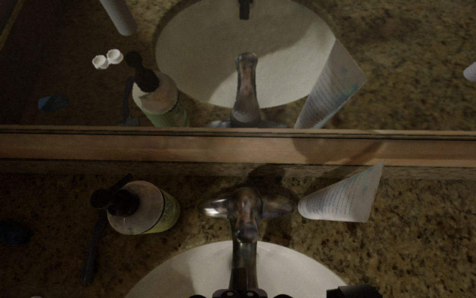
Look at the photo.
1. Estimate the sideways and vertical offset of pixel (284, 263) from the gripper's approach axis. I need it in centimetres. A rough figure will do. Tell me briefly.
Go 10 cm right and 11 cm down.
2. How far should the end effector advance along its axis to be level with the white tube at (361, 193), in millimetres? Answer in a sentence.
For the fingertips to be even with the white tube at (361, 193), the arm must advance 25 mm.
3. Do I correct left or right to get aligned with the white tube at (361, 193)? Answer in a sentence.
To line up with the white tube at (361, 193), the gripper must shift right.
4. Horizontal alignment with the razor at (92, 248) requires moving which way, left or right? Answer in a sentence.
To line up with the razor at (92, 248), the gripper must shift left.
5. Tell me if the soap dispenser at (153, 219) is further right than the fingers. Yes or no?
No.
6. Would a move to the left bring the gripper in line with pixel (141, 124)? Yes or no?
Yes.
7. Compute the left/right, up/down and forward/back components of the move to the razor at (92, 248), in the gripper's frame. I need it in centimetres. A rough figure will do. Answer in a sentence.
It's 22 cm left, 3 cm down and 16 cm forward in the gripper's frame.
